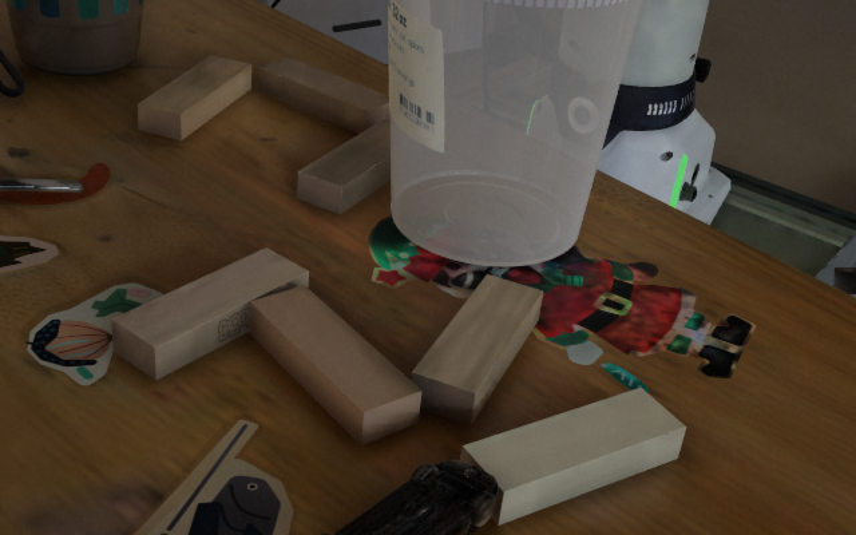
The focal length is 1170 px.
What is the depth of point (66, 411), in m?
0.39
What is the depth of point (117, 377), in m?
0.41
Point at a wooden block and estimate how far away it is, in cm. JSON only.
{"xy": [317, 343], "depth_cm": 41.6}
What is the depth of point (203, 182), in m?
0.54
